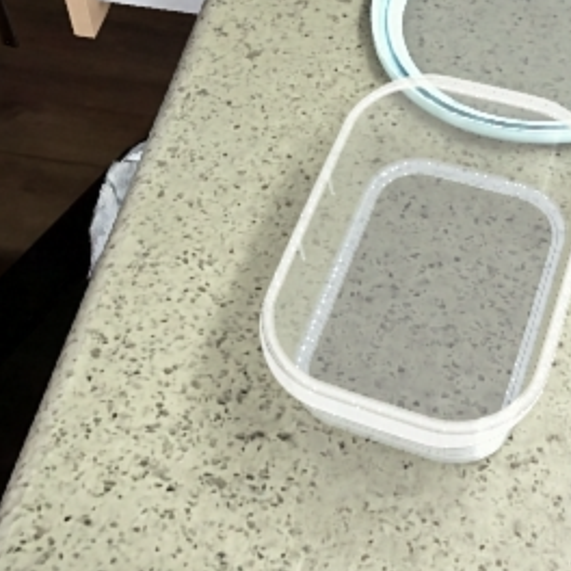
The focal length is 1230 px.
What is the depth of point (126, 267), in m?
0.660
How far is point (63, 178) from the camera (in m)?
1.808
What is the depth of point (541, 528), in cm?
54.3
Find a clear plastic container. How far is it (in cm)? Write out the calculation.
Pixel: (403, 247)
Edge pixels: (372, 439), (490, 84)
Size in the image = √((490 - 372)² + (439 - 84)²) = 374 px
Actual size ≈ 19.0 cm
Distance = focal length × actual size / size in the image = 1230 × 19.0 / 374 = 62.5 cm
